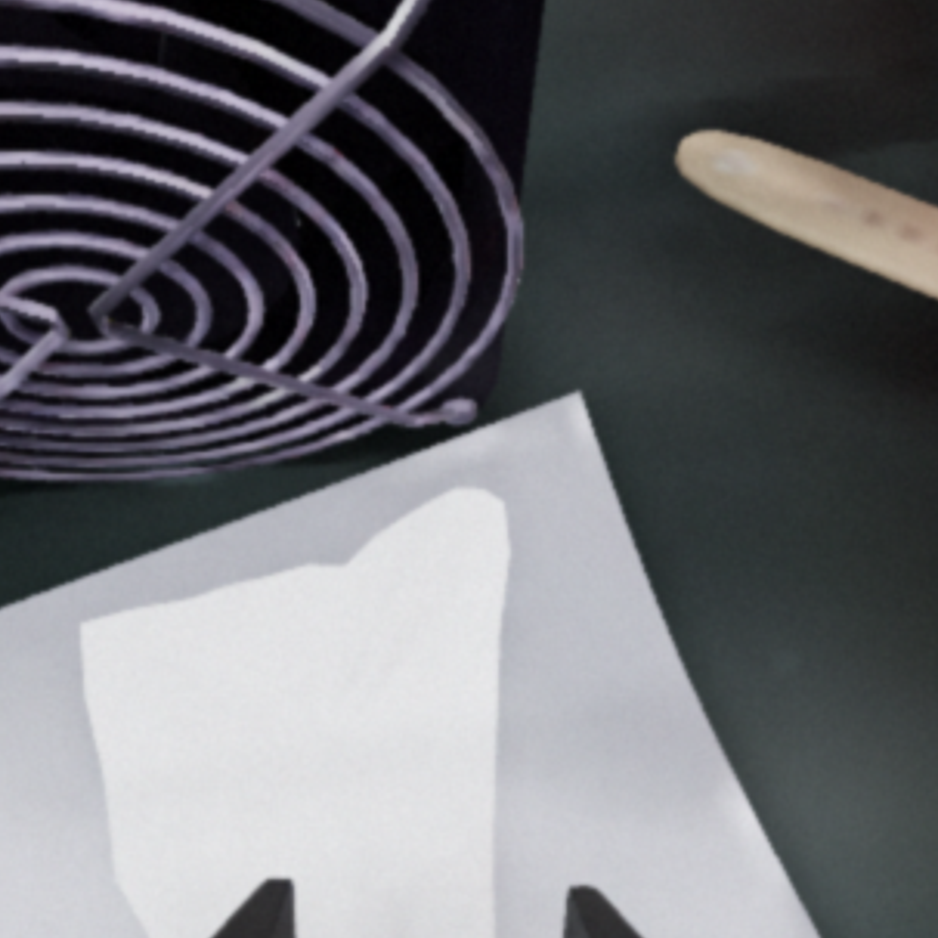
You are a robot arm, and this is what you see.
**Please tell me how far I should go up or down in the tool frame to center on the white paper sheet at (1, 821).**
The TCP, moving up or down in gripper coordinates to center on the white paper sheet at (1, 821), needs to go 31 mm down.

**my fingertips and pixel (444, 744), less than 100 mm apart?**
Yes.

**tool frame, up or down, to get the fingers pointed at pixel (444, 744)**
For pointing at pixel (444, 744), the required vertical shift in the gripper's frame is down.

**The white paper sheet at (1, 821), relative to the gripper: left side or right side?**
Aligning the TCP with the white paper sheet requires a shift to the left.

